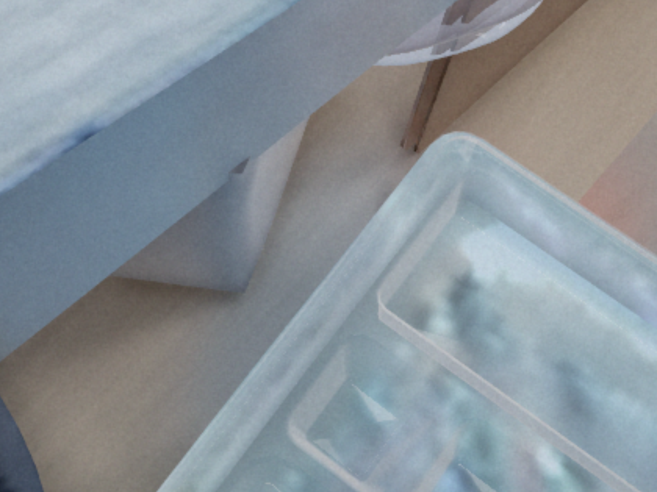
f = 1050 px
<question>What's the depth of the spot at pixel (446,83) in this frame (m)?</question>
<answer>0.424 m</answer>
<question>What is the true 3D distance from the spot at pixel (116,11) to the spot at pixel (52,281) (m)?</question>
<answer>0.083 m</answer>
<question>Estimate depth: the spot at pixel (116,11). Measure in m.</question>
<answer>0.238 m</answer>
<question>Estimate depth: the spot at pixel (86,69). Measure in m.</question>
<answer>0.231 m</answer>
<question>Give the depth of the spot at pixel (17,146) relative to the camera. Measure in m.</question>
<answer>0.223 m</answer>
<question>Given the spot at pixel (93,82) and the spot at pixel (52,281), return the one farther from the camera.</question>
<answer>the spot at pixel (52,281)</answer>
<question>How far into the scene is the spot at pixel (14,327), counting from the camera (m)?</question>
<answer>0.293 m</answer>
